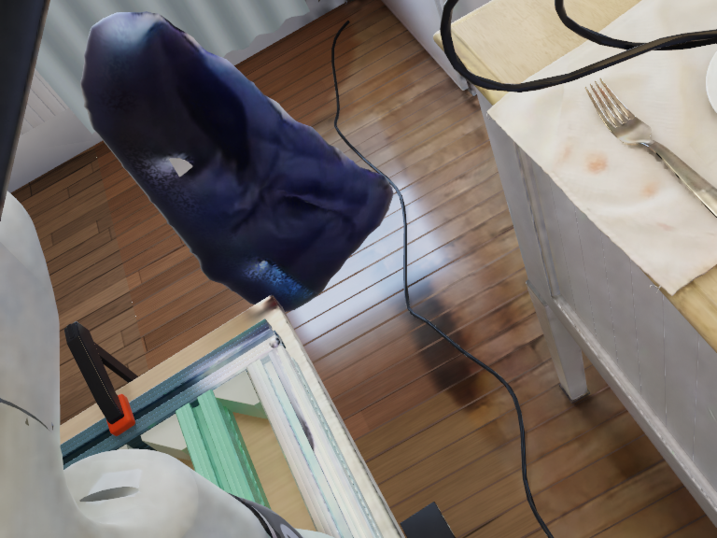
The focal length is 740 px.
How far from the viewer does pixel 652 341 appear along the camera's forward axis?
31.40 inches

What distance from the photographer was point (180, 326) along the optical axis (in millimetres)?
1923

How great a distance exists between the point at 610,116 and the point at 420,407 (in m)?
1.015

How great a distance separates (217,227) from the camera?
0.765 m

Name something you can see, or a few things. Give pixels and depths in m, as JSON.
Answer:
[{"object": "silver fork", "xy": [703, 191], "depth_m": 0.582}]

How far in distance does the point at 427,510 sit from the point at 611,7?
927 millimetres

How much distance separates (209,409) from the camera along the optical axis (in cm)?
64.0

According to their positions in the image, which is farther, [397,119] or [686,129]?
[397,119]

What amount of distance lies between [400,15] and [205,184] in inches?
66.94

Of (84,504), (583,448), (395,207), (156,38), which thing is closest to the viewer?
(84,504)

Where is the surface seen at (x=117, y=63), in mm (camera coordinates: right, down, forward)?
(-199, -170, 609)

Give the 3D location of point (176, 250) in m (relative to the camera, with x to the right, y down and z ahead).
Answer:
(-0.514, -0.052, 2.086)

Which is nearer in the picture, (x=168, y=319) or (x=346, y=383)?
(x=346, y=383)

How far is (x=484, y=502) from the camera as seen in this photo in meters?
1.418

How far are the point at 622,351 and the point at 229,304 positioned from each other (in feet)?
3.873

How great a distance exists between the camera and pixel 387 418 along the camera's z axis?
1.582 m

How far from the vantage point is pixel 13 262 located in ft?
0.815

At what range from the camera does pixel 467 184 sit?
1.870 m
